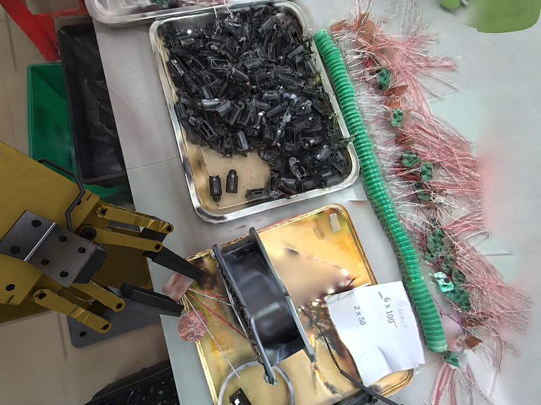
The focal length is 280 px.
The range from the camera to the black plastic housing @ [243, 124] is 39 cm.
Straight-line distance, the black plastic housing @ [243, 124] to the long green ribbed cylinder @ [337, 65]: 20 cm.
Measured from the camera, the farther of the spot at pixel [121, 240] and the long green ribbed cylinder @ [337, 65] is the long green ribbed cylinder @ [337, 65].
